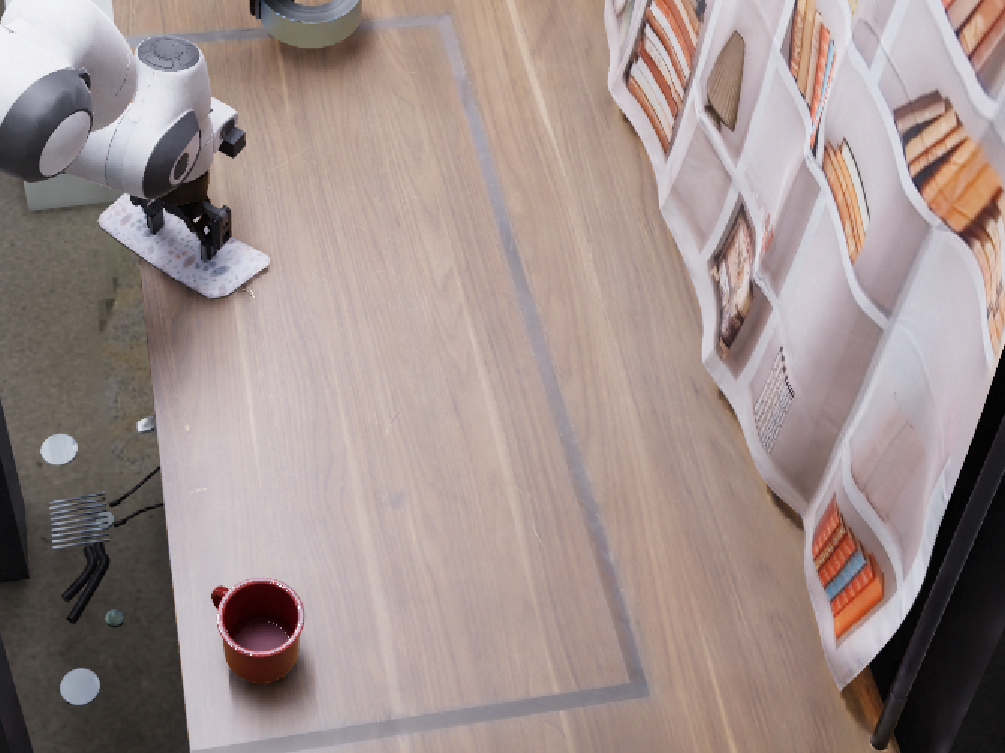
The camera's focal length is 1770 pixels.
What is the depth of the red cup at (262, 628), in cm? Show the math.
Real size ~ 11.0 cm
Opposite edges: (251, 577), (274, 679)
Size in pixels = sqrt((274 - 251)**2 + (679 - 577)**2) = 105 px
Distance = focal length * real size / size in pixels = 1770 * 11.0 / 105 = 185.4 cm
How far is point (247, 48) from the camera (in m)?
2.46
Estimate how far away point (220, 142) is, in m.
2.11
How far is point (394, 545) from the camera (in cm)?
199.3
